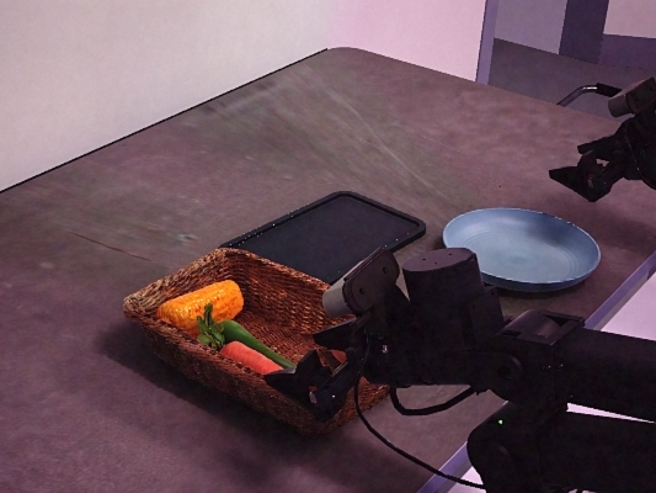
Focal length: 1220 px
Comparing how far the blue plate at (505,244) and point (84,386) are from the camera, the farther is the blue plate at (505,244).
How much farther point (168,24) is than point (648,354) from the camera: 0.9 meters.
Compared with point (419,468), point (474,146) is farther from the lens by 0.7 meters.
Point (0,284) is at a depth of 1.5 meters.
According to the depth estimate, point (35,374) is 1.3 meters from the camera.
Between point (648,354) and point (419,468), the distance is 0.3 meters.
